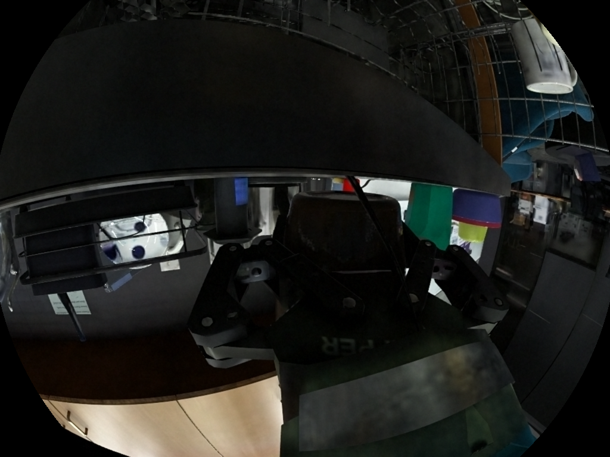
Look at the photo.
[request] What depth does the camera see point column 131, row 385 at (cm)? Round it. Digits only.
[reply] 34
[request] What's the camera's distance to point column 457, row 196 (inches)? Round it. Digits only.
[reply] 13
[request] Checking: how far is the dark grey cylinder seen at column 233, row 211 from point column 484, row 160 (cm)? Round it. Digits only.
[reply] 37
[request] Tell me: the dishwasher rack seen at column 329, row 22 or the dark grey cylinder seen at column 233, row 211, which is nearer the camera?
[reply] dishwasher rack
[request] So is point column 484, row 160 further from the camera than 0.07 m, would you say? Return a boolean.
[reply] true
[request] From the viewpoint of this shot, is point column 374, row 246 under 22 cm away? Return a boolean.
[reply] true
